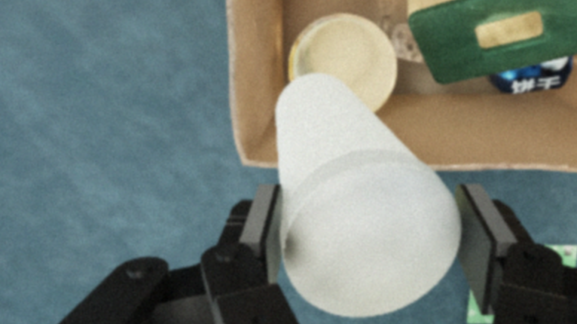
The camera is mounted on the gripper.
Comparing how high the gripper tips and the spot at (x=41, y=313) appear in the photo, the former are higher.
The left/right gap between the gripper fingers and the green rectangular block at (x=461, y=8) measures 6 centimetres right.
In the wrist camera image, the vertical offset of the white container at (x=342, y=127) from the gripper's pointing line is 2 centimetres up.
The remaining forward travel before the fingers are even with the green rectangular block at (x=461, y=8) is 17 centimetres.
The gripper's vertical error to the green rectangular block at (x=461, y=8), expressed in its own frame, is 5 centimetres up.
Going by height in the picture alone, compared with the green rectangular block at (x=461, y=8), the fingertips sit lower.
